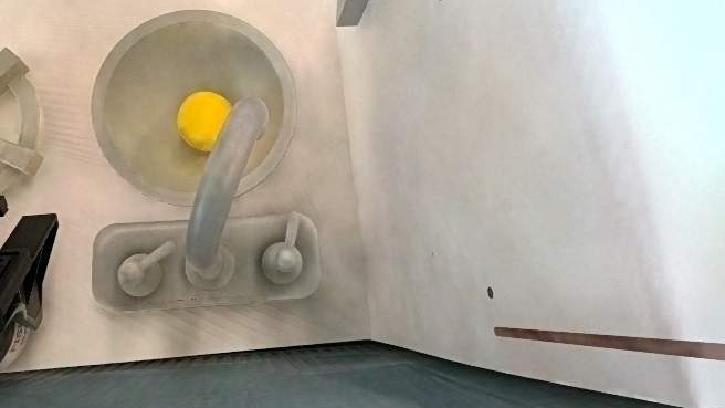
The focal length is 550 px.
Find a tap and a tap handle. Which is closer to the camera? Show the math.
Tap: pixel (207, 208), depth: about 25.4 cm
Tap handle: pixel (286, 254), depth: about 34.7 cm
Compare the depths: 25.4 < 34.7
Closer to the camera: tap
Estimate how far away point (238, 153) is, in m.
0.257
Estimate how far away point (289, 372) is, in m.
0.318
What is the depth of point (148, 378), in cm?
32.6
